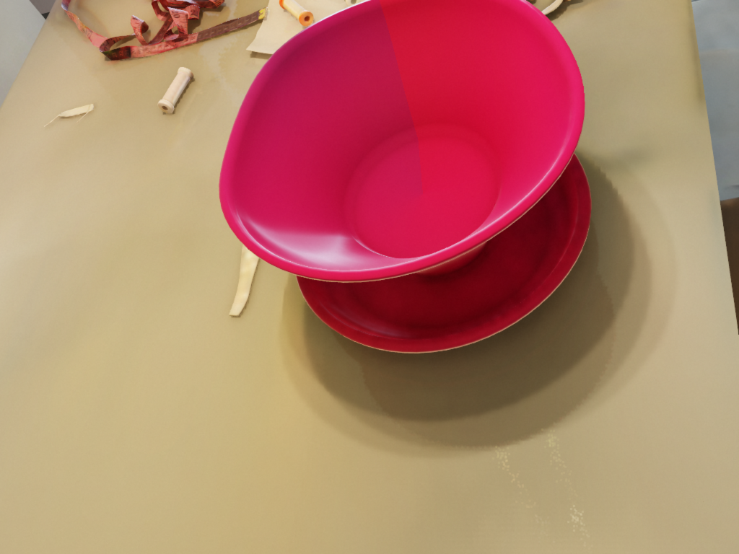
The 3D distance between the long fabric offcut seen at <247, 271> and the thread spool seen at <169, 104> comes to 29 cm.
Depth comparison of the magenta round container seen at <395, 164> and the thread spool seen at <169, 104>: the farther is the thread spool.
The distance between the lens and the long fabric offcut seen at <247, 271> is 70 cm.
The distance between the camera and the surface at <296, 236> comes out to 55 cm.
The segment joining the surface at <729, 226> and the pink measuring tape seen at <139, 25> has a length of 80 cm.
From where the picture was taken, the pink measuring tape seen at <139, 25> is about 96 cm away.
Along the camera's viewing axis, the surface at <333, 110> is 62 cm out.
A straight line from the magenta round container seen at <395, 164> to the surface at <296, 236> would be 13 cm long.
